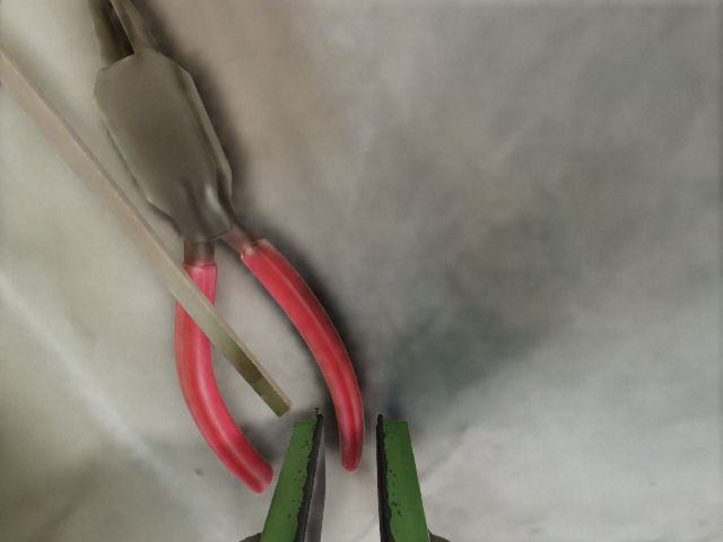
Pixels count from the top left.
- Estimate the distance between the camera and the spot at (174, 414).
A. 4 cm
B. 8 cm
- B.
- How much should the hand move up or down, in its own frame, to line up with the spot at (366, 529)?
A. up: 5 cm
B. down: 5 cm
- B.
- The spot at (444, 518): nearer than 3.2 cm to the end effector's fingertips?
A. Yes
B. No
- B.
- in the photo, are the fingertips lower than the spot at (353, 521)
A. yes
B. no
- B.
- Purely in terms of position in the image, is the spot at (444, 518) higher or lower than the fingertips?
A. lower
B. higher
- A.
